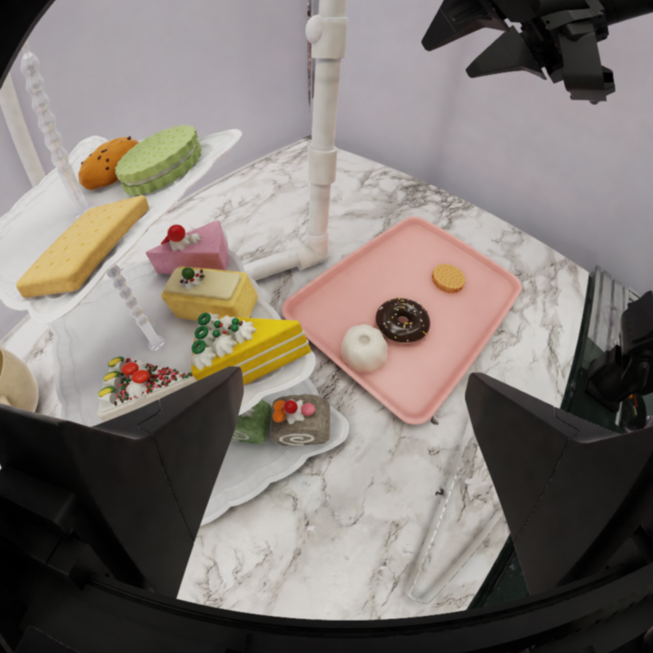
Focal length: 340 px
For this image, determine the depth of the yellow rectangular biscuit at <81, 239>. Give it in inches.
4.1
What's the z-distance of the chocolate donut at <415, 313> from the camera? Give it in inches.
16.1
Can you estimate how far the chocolate donut at <415, 313> is from pixel <502, 490>? Give it in inches.
13.4
depth of the yellow cake slice at <223, 337>
Give it in inches.
7.6
